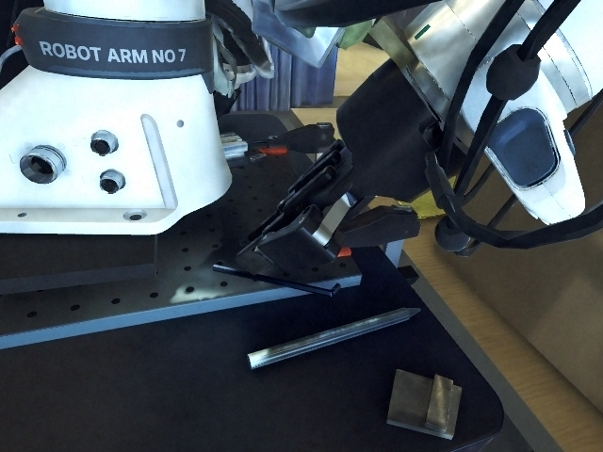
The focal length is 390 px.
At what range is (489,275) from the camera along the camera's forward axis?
410mm

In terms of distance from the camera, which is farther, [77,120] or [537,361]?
[537,361]

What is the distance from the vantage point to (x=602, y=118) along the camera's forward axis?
11.21 inches

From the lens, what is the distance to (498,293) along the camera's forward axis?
401mm

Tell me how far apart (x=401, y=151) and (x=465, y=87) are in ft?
0.165

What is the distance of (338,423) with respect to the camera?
0.233 m

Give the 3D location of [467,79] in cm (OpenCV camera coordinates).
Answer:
(6.6, -5.8, 15.0)

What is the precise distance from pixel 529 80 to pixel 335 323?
0.717 ft

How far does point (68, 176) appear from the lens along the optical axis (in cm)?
29.5

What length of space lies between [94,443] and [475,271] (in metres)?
0.380

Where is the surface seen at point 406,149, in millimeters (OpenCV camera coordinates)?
(54, -39, 197)

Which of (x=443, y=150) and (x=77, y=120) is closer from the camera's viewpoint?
(x=443, y=150)

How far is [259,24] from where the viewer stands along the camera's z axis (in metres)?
0.133

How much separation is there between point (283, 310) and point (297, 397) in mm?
75

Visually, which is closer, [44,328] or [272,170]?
[44,328]

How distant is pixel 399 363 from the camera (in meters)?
0.271

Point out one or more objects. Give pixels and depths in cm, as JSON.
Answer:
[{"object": "metal bracket", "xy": [407, 408], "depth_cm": 23.9}, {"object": "hex key", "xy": [288, 283], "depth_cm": 30.7}, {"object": "pointed rod", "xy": [364, 328], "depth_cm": 28.5}]

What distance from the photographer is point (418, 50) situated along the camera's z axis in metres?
0.179
